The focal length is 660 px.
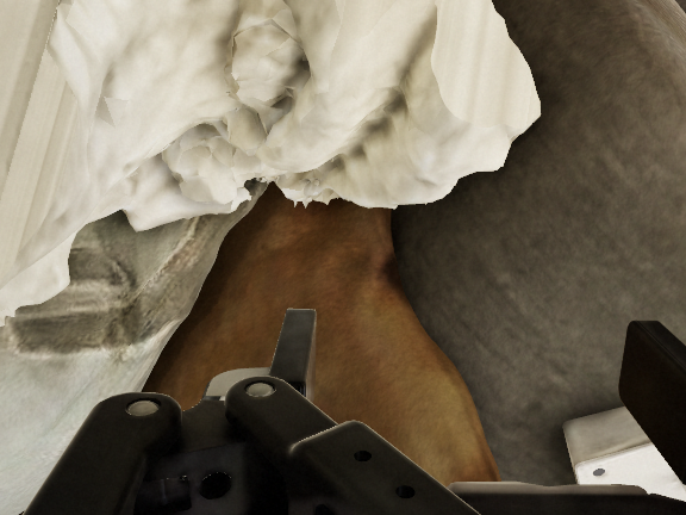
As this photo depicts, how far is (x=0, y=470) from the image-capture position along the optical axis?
240 mm

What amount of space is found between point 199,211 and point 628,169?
149 mm

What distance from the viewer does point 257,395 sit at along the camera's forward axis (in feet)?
0.372

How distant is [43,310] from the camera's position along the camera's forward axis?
9.52 inches

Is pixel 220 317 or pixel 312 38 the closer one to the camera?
pixel 312 38

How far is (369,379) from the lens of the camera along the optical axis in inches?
8.98

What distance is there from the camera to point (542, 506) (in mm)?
92

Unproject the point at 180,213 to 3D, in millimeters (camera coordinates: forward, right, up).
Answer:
(244, -59, 16)

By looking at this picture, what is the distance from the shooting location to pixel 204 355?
0.860 ft

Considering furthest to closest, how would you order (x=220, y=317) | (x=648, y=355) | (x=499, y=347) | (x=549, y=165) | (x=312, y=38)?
(x=220, y=317) → (x=499, y=347) → (x=549, y=165) → (x=312, y=38) → (x=648, y=355)

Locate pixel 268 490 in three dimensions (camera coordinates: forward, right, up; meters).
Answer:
(0.116, -0.013, -0.040)

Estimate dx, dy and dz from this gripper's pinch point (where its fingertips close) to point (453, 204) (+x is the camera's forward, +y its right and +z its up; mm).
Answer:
(69, 9, 40)

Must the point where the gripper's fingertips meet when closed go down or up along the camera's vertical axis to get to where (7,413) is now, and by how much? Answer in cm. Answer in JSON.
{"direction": "down", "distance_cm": 3.3}

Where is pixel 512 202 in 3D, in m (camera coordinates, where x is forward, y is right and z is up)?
(0.224, 0.059, 0.019)

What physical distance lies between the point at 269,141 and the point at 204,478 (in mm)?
127

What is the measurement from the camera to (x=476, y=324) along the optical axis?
9.35 inches

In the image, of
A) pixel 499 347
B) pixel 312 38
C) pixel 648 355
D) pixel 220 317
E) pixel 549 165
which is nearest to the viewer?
pixel 648 355

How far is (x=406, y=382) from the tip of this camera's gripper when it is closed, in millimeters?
63

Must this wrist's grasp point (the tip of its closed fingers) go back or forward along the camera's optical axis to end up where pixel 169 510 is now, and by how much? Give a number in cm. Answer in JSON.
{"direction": "back", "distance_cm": 6.0}

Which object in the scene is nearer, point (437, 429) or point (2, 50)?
point (2, 50)

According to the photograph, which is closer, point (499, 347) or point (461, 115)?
point (461, 115)

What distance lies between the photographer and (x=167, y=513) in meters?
0.110

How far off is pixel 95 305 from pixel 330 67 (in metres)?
0.125

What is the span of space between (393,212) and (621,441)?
0.122m

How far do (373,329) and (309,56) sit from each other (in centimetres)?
9.7

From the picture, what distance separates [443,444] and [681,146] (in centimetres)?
12.6

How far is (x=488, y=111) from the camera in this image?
19.9 centimetres
